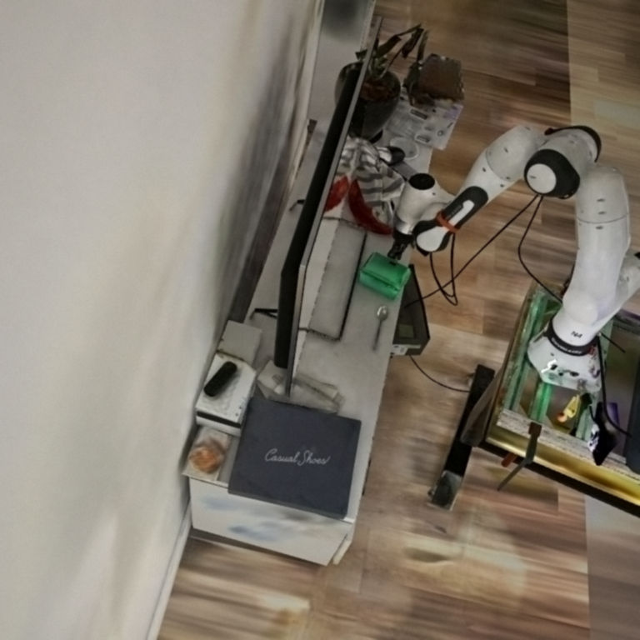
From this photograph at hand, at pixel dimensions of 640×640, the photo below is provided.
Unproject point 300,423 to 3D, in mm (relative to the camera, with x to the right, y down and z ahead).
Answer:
(-53, 279, 1801)

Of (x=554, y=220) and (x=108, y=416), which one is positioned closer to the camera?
(x=108, y=416)

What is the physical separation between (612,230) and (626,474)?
683 mm

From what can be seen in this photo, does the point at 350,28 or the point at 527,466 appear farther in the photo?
the point at 350,28

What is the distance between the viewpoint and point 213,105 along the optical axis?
1156 mm

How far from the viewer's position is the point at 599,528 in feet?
8.014

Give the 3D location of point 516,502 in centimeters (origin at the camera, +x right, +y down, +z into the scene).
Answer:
(72.0, 67.1, 245.5)

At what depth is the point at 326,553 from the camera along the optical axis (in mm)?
2021

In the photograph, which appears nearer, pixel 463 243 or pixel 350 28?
pixel 350 28

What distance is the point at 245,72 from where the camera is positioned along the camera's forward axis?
4.509 feet

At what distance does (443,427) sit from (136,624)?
1.349 meters

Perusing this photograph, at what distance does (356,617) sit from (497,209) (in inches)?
79.08

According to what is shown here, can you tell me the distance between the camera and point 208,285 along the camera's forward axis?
5.090 feet

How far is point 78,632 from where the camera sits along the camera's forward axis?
1090 millimetres

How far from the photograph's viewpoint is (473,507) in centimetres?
242.3

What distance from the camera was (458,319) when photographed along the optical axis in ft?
9.435

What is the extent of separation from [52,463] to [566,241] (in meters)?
2.918
